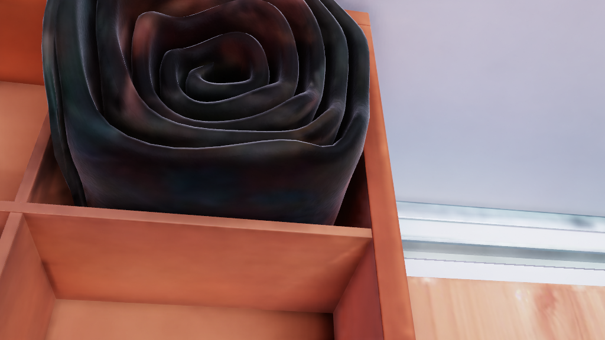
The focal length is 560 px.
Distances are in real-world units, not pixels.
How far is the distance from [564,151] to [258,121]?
18.7 cm

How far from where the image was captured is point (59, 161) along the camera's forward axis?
131 millimetres

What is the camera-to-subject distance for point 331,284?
15.8 cm

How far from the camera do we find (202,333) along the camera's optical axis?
0.162 m

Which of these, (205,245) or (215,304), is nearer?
(205,245)

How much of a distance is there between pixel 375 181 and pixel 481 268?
0.307 ft

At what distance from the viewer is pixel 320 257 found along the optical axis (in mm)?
145

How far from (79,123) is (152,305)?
0.068 meters

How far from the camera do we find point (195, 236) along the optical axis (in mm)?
136

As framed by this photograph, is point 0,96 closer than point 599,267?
Yes

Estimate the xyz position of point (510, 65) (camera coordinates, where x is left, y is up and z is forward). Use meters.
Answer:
(-0.082, 0.041, 0.221)

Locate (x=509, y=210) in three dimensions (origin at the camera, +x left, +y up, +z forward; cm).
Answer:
(-10.2, -2.0, 27.6)

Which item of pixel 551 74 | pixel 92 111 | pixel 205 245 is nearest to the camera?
pixel 92 111

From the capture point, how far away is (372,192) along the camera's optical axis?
0.146 meters

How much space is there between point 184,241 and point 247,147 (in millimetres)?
33

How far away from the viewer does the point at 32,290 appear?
0.453ft

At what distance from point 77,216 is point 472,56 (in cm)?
15.7

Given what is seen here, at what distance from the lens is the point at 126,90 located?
0.415 ft

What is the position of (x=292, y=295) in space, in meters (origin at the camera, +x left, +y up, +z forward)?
(0.003, -0.037, 0.162)

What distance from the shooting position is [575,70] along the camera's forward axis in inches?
8.81

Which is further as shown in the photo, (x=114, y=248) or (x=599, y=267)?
(x=599, y=267)

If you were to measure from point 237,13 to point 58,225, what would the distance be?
0.076m

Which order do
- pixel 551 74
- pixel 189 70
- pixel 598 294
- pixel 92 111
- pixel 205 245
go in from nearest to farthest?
pixel 92 111 → pixel 205 245 → pixel 189 70 → pixel 598 294 → pixel 551 74
